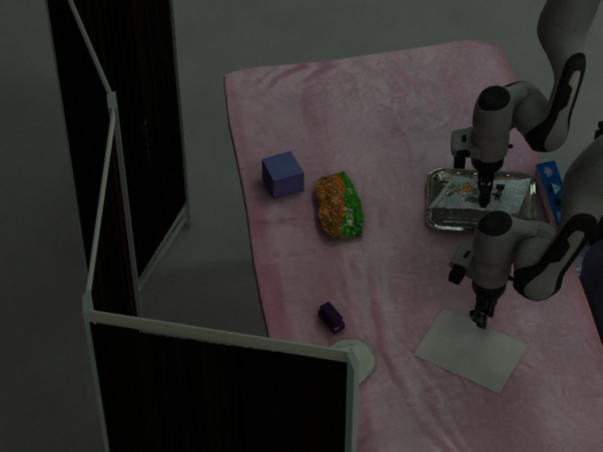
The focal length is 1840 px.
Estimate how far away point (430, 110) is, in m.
4.577
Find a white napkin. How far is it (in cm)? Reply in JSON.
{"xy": [476, 351], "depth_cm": 411.1}
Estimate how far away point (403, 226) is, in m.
4.343
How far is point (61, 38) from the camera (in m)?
3.865
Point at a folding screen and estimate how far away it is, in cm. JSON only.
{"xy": [112, 40], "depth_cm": 432.8}
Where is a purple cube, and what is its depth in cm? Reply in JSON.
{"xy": [290, 180], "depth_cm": 436.3}
